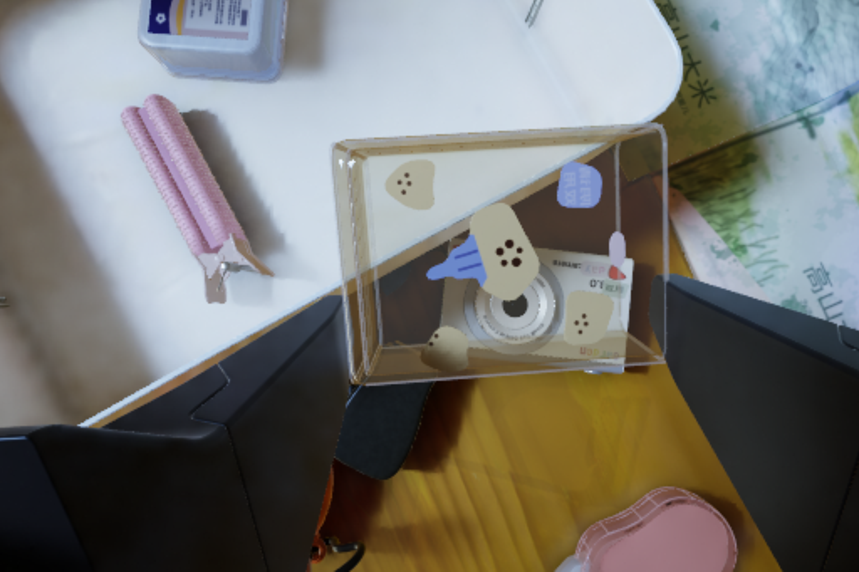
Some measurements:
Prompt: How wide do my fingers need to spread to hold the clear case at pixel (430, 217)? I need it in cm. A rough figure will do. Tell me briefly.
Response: roughly 6 cm

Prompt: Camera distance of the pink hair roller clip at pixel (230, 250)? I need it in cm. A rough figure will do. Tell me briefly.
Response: Maybe 26 cm.

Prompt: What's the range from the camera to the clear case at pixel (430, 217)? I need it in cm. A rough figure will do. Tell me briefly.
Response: 10 cm, roughly.

